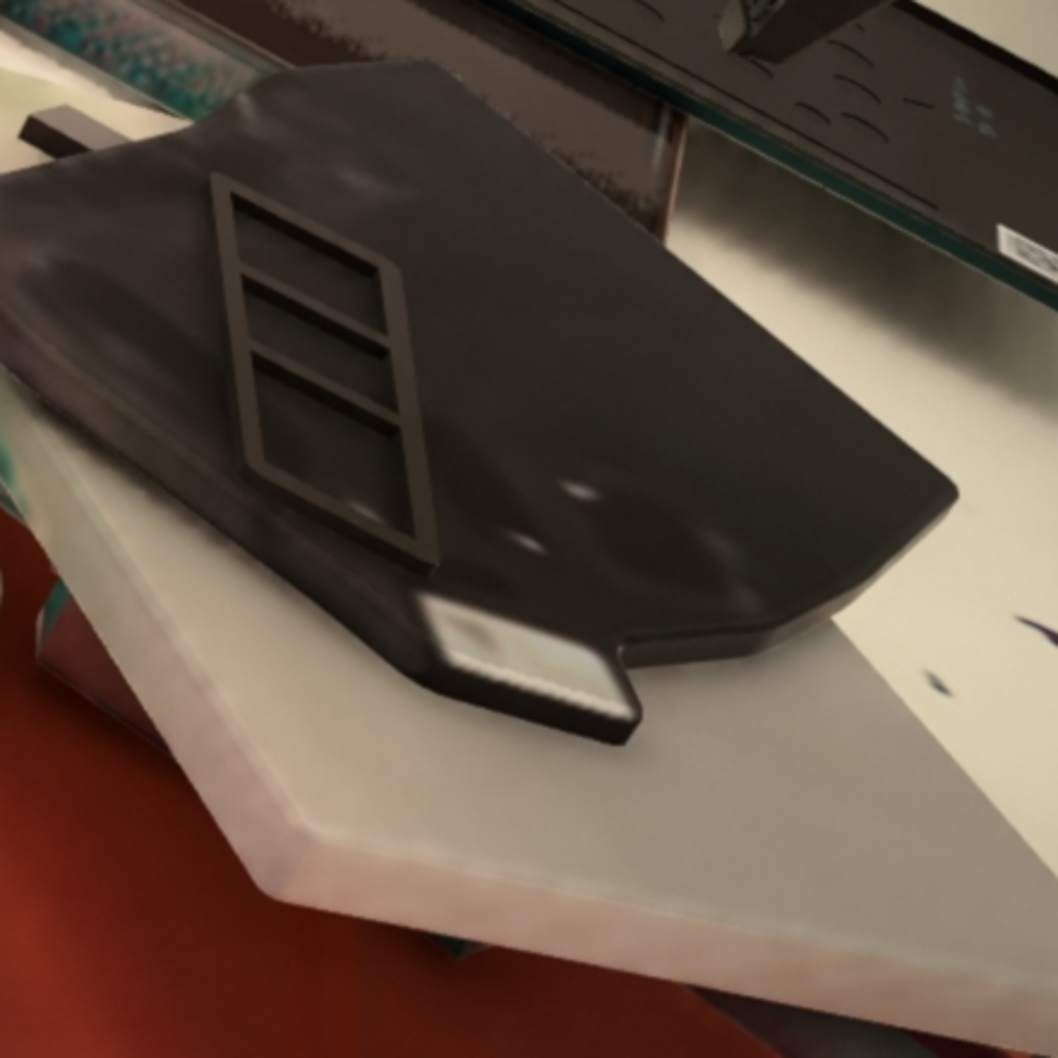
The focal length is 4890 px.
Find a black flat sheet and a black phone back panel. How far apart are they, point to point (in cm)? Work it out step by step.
Black flat sheet: at (550, 485), depth ~ 29.9 cm
Black phone back panel: at (884, 137), depth ~ 47.1 cm
Offset in the image plane ~ 6.0 cm
Depth offset = 47.1 - 29.9 = 17.2 cm
Total distance = sqrt(offset in the image plane**2 + depth offset**2) = sqrt(6.0**2 + 17.2**2) = 18.2 cm
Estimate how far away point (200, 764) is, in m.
0.260
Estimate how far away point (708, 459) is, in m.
0.314
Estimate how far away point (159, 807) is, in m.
0.296
